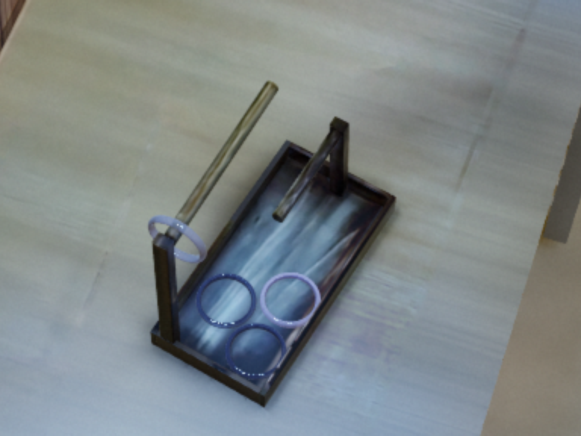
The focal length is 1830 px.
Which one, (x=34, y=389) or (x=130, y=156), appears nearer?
(x=34, y=389)

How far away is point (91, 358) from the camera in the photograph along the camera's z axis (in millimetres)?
2072

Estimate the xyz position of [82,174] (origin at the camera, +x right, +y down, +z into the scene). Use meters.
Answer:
(-0.249, -0.052, 2.187)

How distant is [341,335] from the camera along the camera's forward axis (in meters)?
2.09

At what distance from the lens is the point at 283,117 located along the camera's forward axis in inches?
87.83

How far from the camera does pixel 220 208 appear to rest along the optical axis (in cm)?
216.8

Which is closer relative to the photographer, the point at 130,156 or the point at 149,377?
the point at 149,377

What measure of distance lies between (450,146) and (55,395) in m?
0.56

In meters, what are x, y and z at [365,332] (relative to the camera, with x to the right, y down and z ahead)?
(0.086, 0.131, 2.093)

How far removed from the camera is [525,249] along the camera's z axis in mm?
2149

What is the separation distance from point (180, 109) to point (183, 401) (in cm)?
38.6

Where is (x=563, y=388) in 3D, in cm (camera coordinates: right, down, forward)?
(42.8, 26.7, 287.0)

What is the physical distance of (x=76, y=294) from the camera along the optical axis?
6.923 ft

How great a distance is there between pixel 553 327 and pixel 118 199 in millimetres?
994

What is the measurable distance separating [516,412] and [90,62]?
97.3 centimetres

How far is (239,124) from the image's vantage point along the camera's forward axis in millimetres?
1929

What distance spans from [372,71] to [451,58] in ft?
0.33

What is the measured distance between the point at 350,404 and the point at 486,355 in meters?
0.17

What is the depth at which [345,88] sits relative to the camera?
2.25m

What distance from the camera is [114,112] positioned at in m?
2.23
